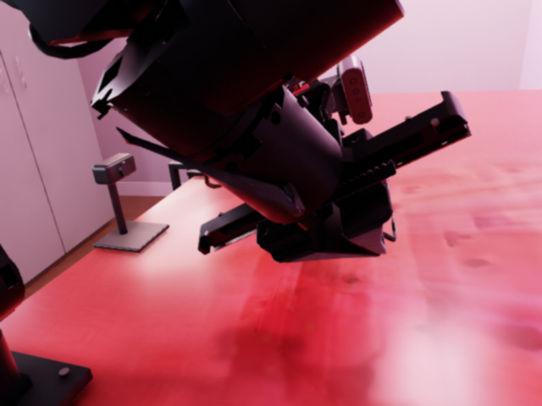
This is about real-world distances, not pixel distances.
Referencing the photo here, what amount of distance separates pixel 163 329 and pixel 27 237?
1.743 m

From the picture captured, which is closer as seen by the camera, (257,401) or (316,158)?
(316,158)

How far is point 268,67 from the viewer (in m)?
0.147

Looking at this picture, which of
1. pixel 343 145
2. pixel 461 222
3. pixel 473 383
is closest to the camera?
pixel 343 145

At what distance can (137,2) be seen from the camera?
0.567ft

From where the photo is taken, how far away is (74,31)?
0.476 feet

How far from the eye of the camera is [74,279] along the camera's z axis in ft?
1.772

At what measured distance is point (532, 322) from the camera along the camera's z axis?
0.399m

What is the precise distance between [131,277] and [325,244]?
36.2cm

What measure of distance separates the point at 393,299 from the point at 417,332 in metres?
0.053

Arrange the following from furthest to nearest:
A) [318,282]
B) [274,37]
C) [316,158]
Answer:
[318,282]
[316,158]
[274,37]

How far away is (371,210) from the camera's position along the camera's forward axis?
0.219 meters

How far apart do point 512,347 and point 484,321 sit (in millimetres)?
36

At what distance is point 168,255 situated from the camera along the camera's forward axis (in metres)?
0.578

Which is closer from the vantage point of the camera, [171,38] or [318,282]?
[171,38]

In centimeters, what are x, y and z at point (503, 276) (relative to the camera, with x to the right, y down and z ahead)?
(26.0, 8.2, 46.9)

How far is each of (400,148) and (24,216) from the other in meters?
2.017

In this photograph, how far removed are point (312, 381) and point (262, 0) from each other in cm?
31.4

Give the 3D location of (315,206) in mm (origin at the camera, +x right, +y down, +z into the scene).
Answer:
(22, 2, 210)

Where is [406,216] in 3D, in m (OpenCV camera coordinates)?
(0.201, 0.020, 0.625)

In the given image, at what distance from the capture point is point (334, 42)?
14.1cm

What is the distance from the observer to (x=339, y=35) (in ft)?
0.453

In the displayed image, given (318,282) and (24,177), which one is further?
(24,177)
